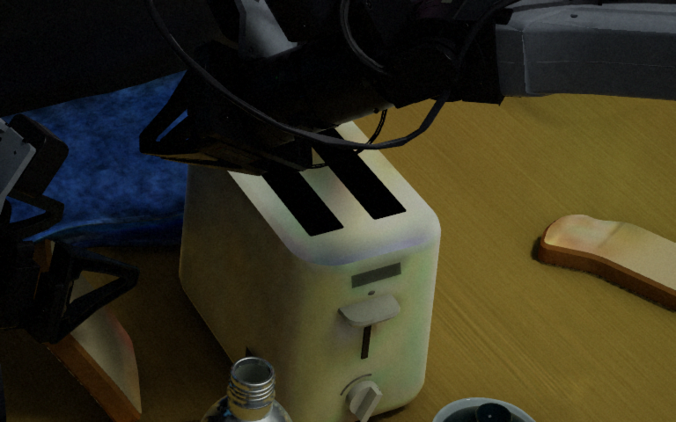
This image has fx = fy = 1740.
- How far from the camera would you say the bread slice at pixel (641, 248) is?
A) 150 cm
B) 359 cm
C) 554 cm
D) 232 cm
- A
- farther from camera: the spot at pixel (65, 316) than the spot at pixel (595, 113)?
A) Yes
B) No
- B
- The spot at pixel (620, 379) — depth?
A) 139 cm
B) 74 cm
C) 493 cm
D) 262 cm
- A
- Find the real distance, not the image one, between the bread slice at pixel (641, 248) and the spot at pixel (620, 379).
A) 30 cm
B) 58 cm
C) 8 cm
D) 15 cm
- D
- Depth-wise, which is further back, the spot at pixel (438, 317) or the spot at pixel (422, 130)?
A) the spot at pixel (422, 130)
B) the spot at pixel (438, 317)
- B
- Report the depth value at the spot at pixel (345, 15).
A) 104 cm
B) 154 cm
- A
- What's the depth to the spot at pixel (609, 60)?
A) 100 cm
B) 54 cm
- A
